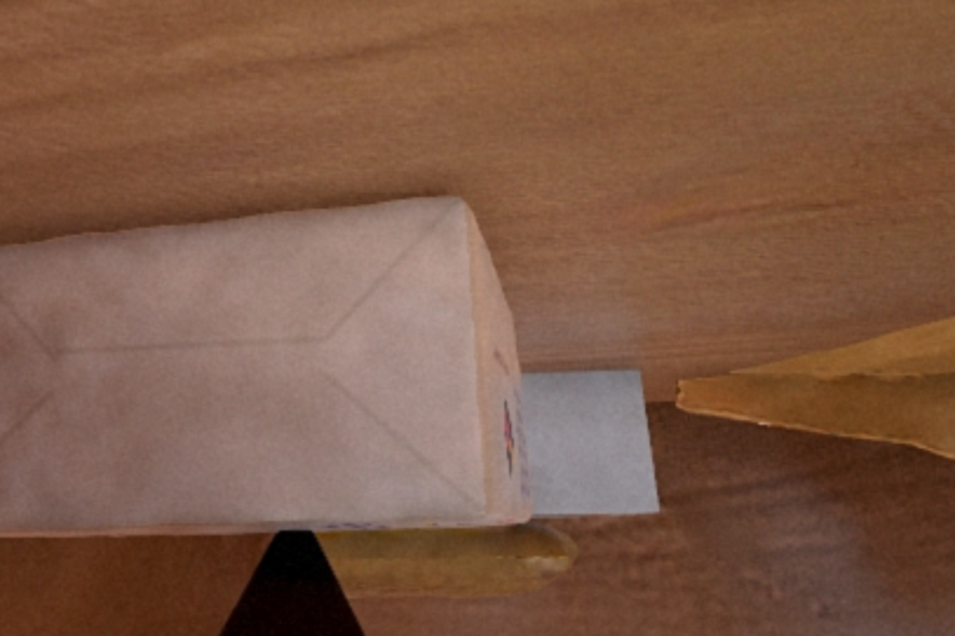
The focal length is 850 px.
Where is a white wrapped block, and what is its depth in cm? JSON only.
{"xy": [409, 308], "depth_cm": 9.7}
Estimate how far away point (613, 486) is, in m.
0.207
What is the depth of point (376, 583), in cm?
21.4
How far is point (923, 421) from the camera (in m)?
0.201
